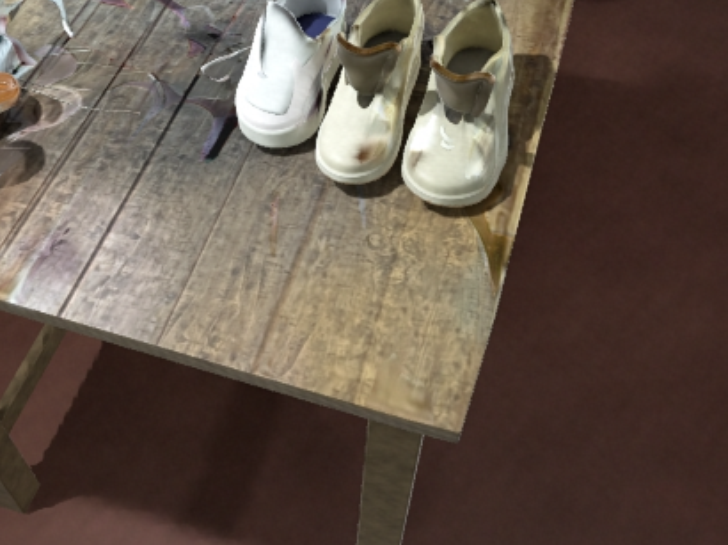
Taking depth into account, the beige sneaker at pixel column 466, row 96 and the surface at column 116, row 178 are 41.0 cm apart.
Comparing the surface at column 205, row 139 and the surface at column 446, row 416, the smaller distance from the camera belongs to the surface at column 446, row 416.
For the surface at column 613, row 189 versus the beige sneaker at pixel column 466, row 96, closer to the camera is the beige sneaker at pixel column 466, row 96.
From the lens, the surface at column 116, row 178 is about 97.3 cm away.
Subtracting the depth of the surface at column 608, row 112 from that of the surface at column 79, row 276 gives -145.6 cm.
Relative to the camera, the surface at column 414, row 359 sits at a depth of 84.6 cm.
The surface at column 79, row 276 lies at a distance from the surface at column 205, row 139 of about 23.5 cm.
